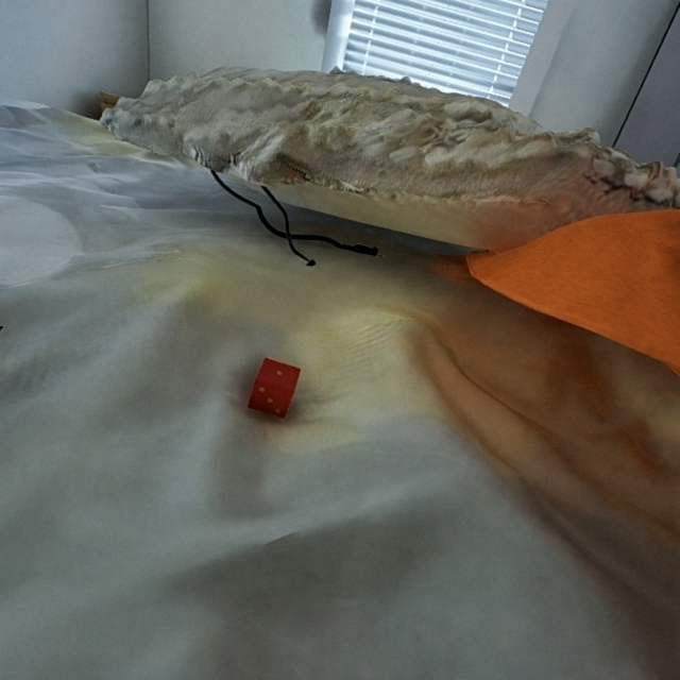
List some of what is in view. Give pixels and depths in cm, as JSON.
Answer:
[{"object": "black cable", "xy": [364, 249], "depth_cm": 35.1}, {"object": "orange towel", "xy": [601, 289], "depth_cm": 9.8}]

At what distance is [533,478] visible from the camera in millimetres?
125

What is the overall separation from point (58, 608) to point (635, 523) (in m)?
0.15

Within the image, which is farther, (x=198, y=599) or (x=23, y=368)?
(x=23, y=368)

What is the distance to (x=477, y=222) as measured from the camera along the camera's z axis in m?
0.24

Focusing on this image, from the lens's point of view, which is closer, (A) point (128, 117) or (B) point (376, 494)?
(B) point (376, 494)

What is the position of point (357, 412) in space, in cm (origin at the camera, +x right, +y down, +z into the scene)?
(0.6, 2.7, 12.9)

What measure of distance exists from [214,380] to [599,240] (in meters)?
0.15

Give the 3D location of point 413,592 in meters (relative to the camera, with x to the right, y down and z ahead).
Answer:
(0.017, 0.058, 0.081)

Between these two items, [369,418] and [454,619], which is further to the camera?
[369,418]

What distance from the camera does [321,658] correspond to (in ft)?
0.24

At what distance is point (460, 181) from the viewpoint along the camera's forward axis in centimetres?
22.1

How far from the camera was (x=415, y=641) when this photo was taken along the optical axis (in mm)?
75

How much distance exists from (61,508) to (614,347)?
11.01 inches

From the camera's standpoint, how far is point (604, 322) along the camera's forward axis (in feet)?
0.28

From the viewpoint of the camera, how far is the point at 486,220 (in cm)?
23.8

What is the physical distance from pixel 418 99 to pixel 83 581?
1.012 ft

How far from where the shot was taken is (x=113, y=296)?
166mm
